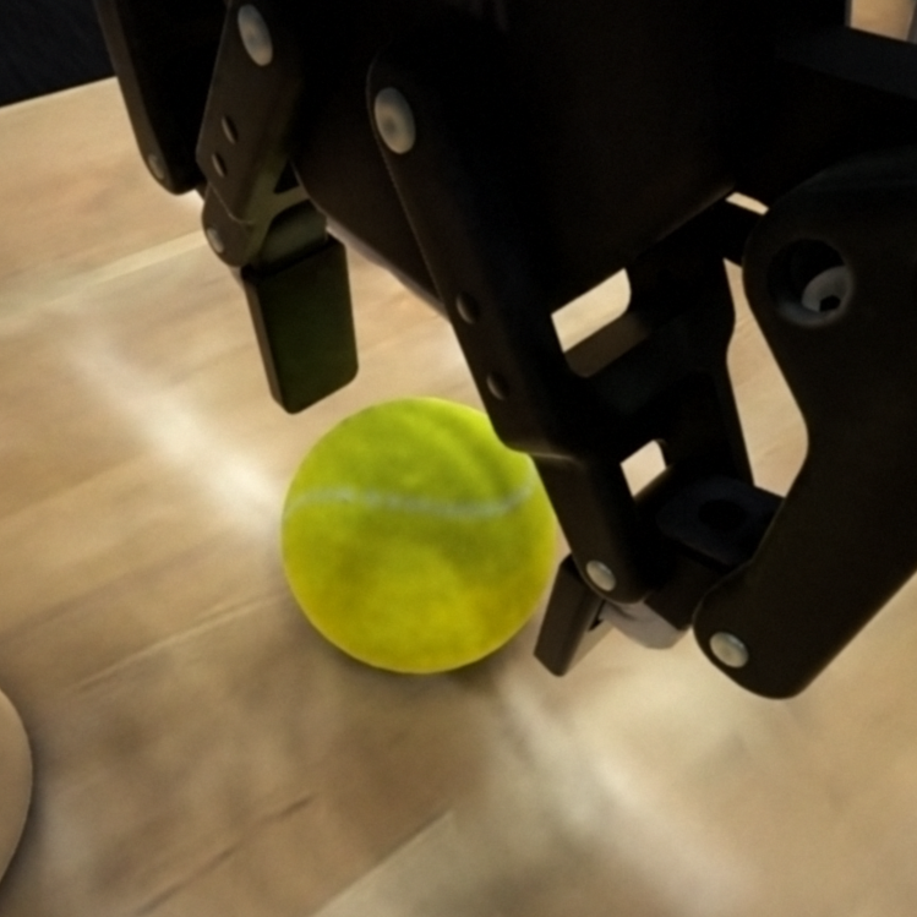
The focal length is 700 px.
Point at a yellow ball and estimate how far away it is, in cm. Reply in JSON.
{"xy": [398, 487], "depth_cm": 13.4}
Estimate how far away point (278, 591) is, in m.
0.189
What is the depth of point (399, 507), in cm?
13.3
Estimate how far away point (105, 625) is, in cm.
18.3
